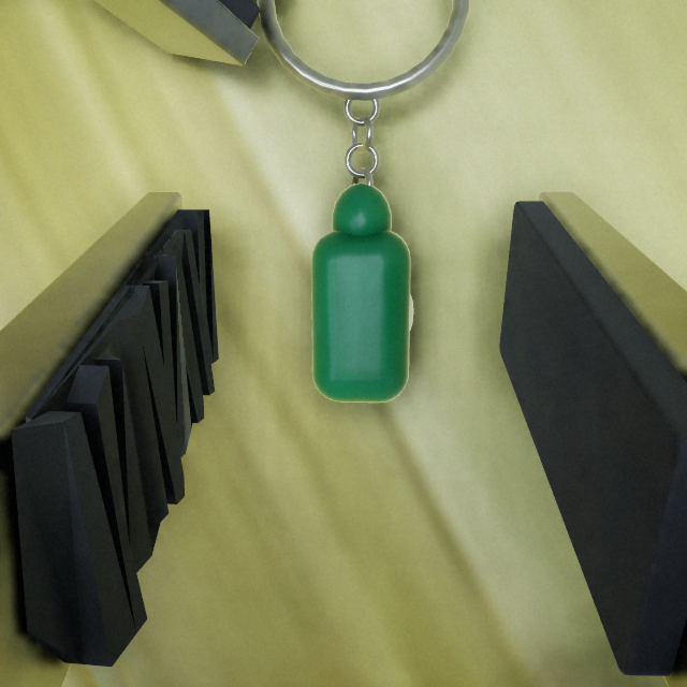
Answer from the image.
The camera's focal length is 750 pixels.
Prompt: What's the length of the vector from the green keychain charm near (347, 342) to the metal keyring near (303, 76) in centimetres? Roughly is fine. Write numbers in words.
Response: three centimetres

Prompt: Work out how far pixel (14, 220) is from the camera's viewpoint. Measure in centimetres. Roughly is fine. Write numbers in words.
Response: eleven centimetres

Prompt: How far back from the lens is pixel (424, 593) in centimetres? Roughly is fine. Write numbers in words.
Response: eleven centimetres

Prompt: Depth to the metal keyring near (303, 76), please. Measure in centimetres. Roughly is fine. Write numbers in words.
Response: nine centimetres

